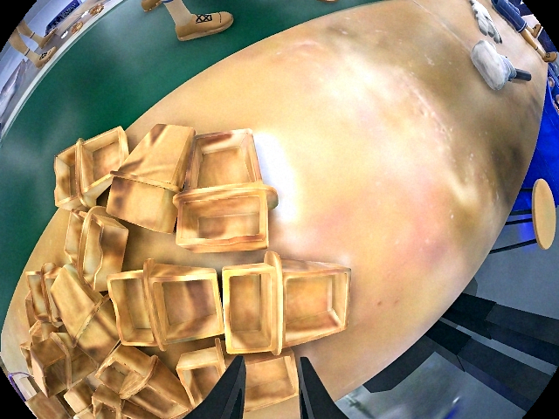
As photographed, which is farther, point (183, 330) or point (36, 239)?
point (36, 239)

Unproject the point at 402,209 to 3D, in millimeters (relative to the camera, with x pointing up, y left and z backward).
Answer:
(0, -103, -167)

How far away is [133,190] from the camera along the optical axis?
0.137m

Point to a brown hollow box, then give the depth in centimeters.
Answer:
(223, 182), 16.5 centimeters

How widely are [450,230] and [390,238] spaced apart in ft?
0.228

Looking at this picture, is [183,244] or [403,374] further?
[403,374]

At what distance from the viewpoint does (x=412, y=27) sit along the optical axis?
195mm

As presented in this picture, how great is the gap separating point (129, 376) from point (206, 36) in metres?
0.385

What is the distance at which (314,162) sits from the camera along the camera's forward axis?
17.2 cm

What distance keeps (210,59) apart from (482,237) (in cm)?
35.6

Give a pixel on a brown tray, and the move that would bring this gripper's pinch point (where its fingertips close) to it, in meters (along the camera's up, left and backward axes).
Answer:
[319, 296], offset (0.005, -0.033, -0.072)

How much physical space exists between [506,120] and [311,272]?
354 millimetres

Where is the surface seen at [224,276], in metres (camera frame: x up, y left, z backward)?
(-0.038, 0.031, -0.121)

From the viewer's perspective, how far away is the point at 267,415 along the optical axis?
14.7cm

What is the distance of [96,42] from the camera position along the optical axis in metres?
0.217

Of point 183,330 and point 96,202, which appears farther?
point 96,202

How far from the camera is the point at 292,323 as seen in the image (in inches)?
5.88

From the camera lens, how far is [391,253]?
16.3 centimetres

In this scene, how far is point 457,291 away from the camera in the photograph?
0.160 meters
